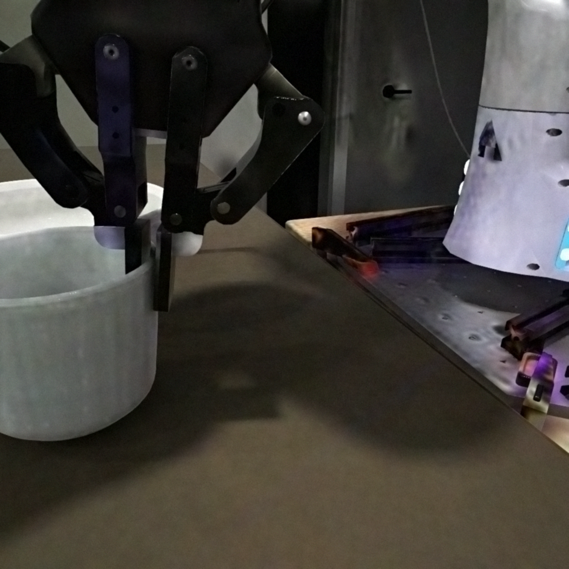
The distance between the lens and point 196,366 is 29.7 cm.
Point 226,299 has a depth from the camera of 38.3 cm.
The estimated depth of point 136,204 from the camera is 20.7 cm.
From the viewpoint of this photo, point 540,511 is 20.4 cm away.
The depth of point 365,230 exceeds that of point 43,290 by 40.4 cm.
